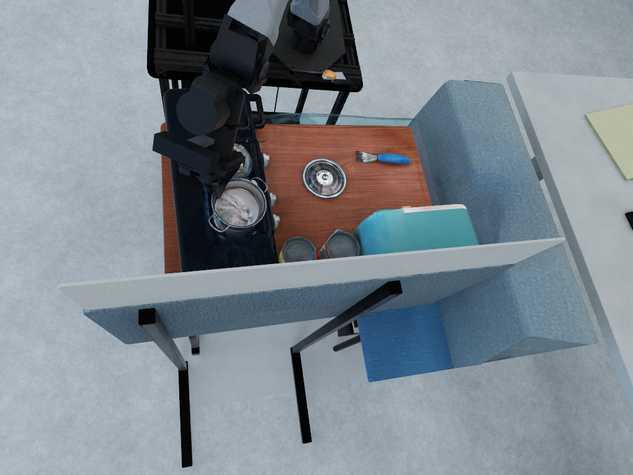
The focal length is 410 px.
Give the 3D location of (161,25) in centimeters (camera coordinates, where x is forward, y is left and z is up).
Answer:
(91.2, 34.1, 46.8)

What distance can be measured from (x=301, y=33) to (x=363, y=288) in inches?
22.02

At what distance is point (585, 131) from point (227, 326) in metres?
1.07

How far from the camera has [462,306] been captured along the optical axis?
99.7 cm

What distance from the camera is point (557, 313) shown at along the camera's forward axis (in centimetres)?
81.5

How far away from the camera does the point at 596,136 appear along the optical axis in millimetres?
1133

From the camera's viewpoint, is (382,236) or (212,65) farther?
(382,236)

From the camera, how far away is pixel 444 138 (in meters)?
1.04

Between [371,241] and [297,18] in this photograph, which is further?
[297,18]

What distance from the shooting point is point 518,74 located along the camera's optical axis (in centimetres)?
115.2

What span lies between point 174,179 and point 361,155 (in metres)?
0.42

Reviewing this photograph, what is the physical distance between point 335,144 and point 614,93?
902 mm

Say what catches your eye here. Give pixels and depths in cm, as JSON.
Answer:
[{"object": "silver pot", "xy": [237, 212], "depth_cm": 76.9}, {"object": "fork", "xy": [369, 159], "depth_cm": 95.8}, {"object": "silver lid", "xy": [314, 179], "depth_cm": 90.4}]

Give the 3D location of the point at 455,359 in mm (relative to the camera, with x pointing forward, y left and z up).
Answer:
(1029, -347, -304)

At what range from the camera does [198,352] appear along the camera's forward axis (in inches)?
51.98

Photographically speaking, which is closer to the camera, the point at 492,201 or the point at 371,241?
the point at 371,241

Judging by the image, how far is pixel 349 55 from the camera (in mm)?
1028

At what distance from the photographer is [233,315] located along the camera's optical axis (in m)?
0.71
